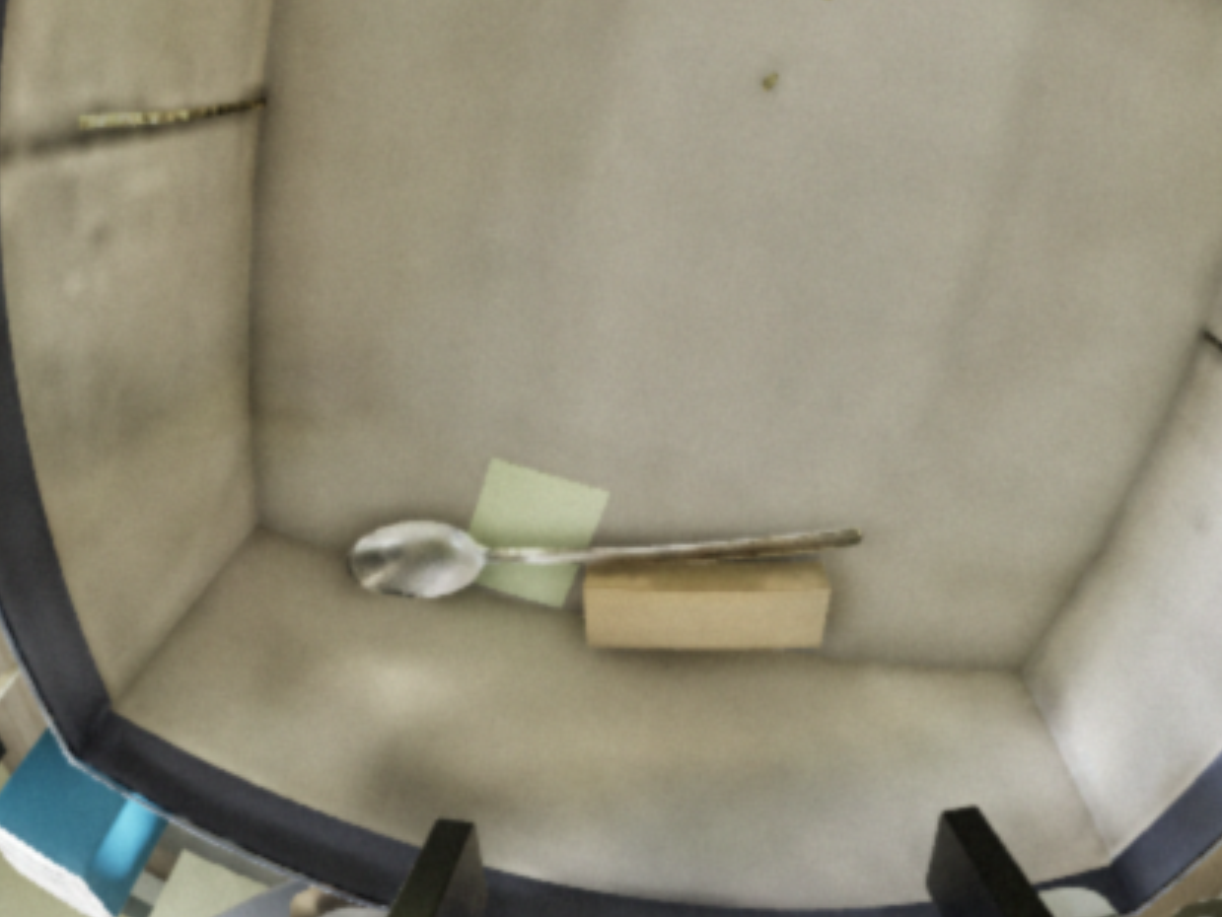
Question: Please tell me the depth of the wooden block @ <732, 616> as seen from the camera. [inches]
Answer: 8.2 in.

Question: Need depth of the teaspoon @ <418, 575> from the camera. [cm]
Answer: 21.7 cm.

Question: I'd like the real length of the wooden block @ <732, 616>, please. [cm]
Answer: 7.5 cm.

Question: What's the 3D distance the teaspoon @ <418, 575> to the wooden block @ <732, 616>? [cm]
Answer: 10.3 cm.

